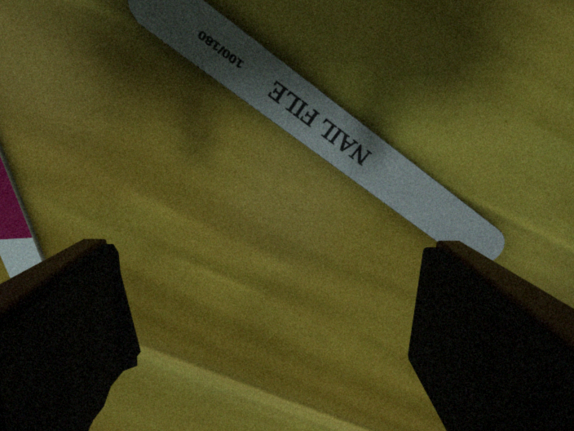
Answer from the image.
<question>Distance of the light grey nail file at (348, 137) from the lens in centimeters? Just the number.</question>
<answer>13.0</answer>
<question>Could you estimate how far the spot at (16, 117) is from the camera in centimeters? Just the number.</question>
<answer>13.3</answer>
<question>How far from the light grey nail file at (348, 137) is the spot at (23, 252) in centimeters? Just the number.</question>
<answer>15.7</answer>
